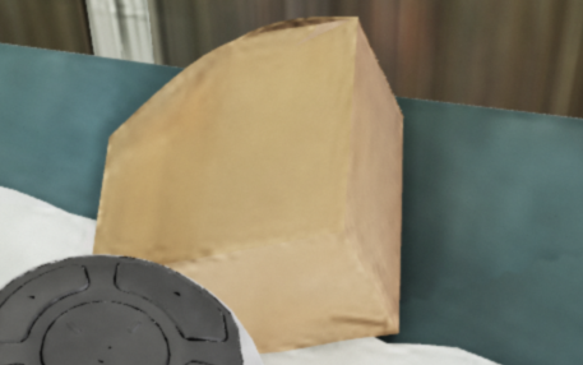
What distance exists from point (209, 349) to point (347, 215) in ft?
1.17

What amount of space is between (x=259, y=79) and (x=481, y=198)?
124 mm

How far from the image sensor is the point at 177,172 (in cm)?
84.3

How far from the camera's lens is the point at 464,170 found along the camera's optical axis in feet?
2.92

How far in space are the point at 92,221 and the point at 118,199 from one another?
0.107 ft

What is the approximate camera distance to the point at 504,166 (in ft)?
2.93

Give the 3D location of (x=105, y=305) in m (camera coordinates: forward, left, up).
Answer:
(0.450, 0.047, -0.031)

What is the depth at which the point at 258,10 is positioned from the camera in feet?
4.16

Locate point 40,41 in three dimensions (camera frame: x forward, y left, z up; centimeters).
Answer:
(130.5, 18.3, 10.3)

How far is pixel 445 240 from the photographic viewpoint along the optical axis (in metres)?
0.87

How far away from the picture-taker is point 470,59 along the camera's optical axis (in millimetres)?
1282

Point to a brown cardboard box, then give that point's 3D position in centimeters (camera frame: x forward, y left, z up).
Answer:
[281,129], at (83.8, 0.5, 2.5)

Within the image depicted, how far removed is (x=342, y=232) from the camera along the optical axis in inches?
31.18

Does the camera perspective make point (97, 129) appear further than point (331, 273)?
Yes

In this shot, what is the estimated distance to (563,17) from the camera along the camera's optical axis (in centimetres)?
123.0

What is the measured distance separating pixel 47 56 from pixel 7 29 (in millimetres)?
368
